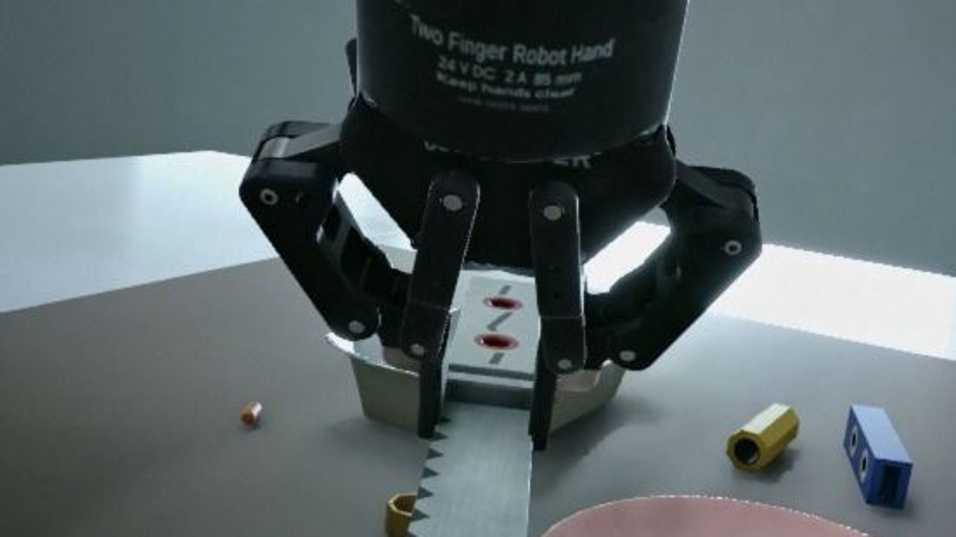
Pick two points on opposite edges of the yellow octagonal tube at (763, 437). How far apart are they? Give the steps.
Physical size ≈ 2.7 cm
Opposite edges: (750, 420), (777, 455)
Apparent size = √((777 − 750)² + (455 − 420)²) = 44 px
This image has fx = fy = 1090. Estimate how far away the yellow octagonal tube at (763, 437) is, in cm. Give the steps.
Depth = focal length × physical size / apparent size = 1090 × 2.7 / 44 = 66.9 cm
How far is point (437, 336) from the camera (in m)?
0.30
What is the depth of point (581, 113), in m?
0.23
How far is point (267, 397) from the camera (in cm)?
72.0
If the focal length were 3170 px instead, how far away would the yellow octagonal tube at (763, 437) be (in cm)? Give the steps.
Depth = focal length × physical size / apparent size = 3170 × 2.7 / 44 = 194.5 cm
